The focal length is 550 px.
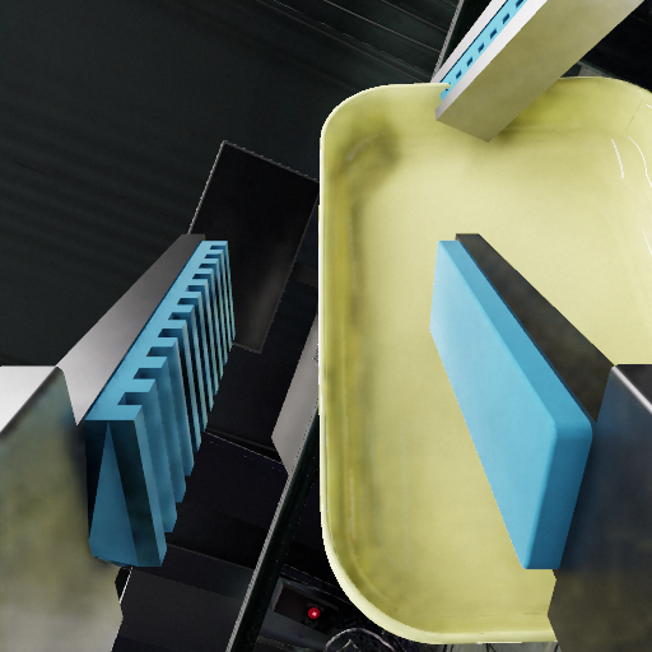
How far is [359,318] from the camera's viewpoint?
0.416 ft

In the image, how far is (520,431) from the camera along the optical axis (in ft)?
0.162

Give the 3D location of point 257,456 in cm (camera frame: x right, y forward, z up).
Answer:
(-19.8, 161.1, -37.9)

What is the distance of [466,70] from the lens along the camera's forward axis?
0.130 metres

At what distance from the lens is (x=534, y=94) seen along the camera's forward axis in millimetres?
130

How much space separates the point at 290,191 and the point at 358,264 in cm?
150.5

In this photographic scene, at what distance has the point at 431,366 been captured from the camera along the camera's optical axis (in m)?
0.121

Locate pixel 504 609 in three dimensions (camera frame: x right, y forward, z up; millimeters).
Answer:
(31, 95, -49)

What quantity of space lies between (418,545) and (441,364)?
38 mm

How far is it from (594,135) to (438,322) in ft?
0.315

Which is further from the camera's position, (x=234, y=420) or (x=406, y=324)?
(x=234, y=420)

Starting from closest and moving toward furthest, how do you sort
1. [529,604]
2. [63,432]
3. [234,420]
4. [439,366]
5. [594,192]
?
[63,432], [529,604], [439,366], [594,192], [234,420]

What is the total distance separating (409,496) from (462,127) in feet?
0.298

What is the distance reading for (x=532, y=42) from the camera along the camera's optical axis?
11.7 cm

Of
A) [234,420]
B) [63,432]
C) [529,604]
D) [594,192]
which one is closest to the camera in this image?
[63,432]

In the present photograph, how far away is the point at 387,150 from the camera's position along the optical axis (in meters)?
0.150

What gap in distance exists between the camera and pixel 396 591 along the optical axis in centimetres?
9.9

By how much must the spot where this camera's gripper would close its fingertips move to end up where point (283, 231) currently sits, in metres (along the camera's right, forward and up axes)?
(-0.123, 1.501, 0.266)

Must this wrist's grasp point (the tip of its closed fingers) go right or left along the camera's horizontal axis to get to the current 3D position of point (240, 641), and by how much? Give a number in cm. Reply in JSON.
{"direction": "left", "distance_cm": 16.4}

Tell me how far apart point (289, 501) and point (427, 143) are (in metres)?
0.994

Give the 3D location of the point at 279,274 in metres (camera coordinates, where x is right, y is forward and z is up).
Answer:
(-0.134, 1.592, 0.148)

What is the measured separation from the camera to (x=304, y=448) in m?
1.064

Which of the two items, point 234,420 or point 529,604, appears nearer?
point 529,604

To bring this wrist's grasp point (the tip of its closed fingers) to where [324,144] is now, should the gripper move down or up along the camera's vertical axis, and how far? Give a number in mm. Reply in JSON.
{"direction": "up", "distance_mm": 36}

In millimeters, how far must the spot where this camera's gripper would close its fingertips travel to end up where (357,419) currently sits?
37

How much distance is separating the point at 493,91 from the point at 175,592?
6.216ft
